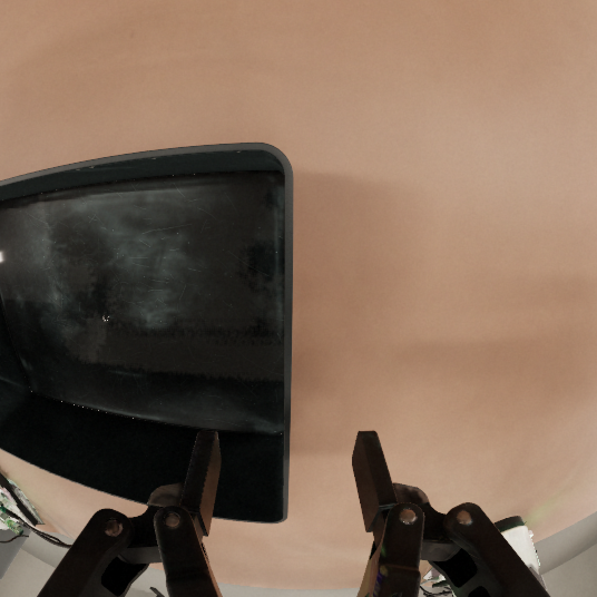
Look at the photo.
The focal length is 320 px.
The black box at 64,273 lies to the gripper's left.
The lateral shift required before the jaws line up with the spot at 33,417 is 0.27 m to the left.
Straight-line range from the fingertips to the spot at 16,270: 0.30 m.
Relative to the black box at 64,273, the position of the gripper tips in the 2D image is lower.
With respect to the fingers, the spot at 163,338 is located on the left.
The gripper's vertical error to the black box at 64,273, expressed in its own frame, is 0.04 m up.
